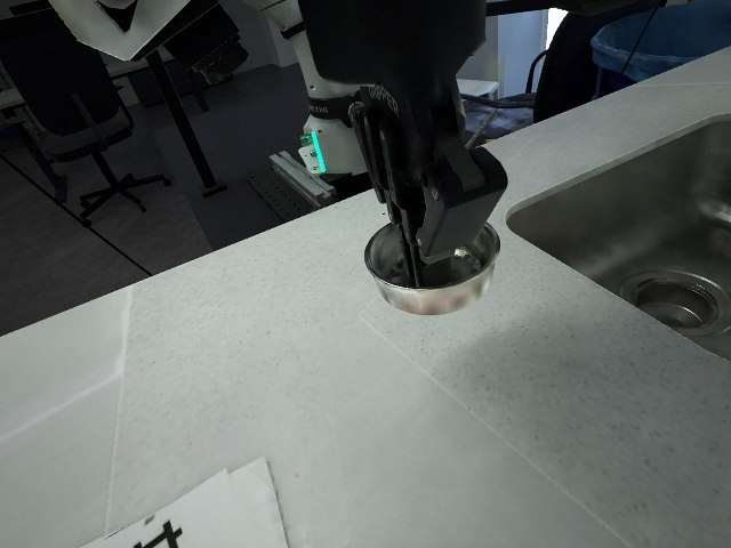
pixel column 311, row 467 camera distance ... 0.265 m
pixel column 571, row 48 vs pixel column 329, row 360 nearer ... pixel column 329, row 360
pixel column 345, row 18 camera distance ... 0.149 m
pixel column 276, row 151 depth estimate ... 1.127 m
straight-line distance pixel column 329, row 360 to pixel column 404, row 465 ... 0.104 m
